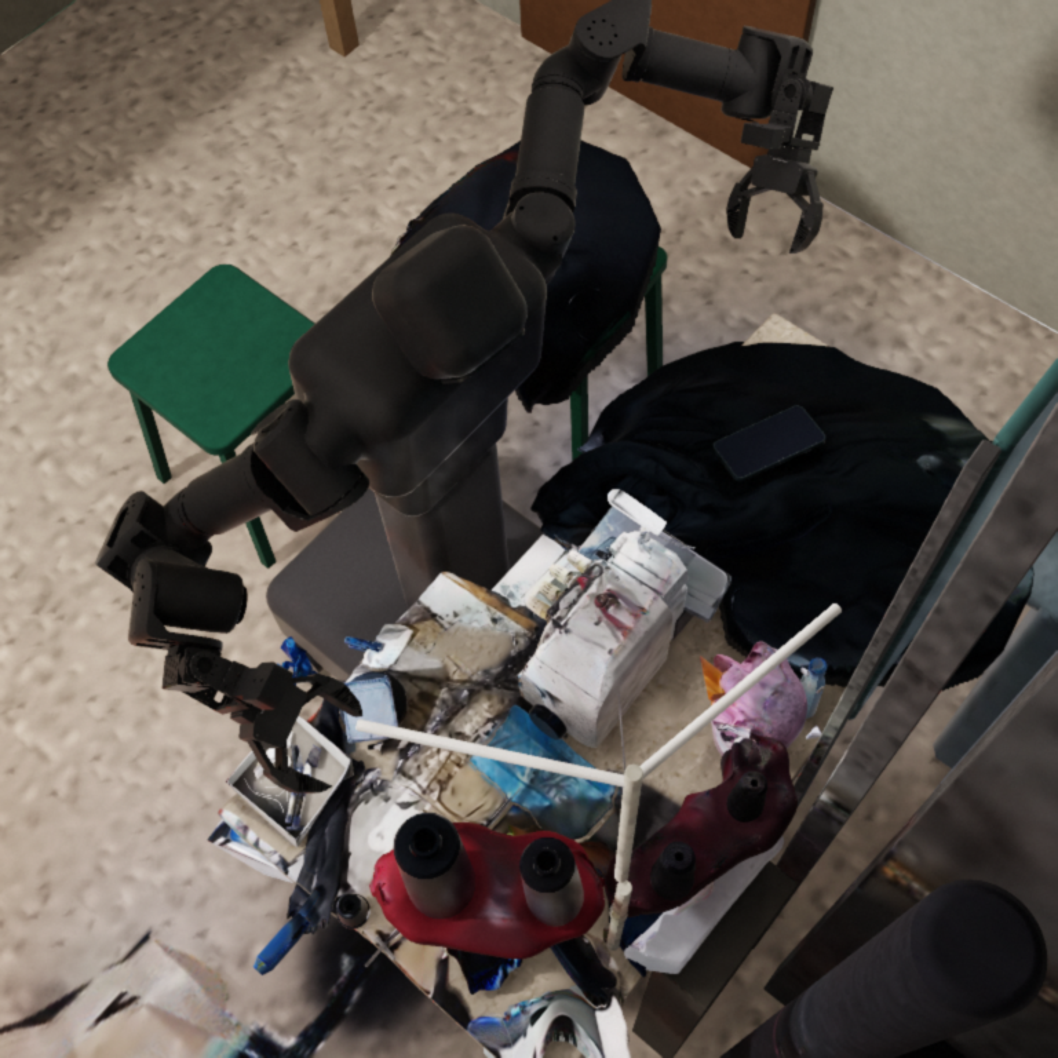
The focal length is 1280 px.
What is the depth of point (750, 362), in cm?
206.9
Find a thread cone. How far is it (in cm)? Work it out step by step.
Position in the image: (434, 854)
Edge pixels: (402, 878), (466, 852)
Size in the image = √((466 - 402)² + (878 - 852)²) = 69 px
True size ≈ 7.7 cm
Distance = focal length · true size / size in the image = 1280 · 7.7 / 69 = 142.8 cm
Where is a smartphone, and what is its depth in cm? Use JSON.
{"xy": [781, 437], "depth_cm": 192.5}
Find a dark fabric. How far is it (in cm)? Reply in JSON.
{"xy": [531, 385], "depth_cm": 239.4}
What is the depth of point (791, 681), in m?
1.672
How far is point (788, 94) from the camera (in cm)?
184.6
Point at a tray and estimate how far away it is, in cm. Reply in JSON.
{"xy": [263, 792], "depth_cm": 179.1}
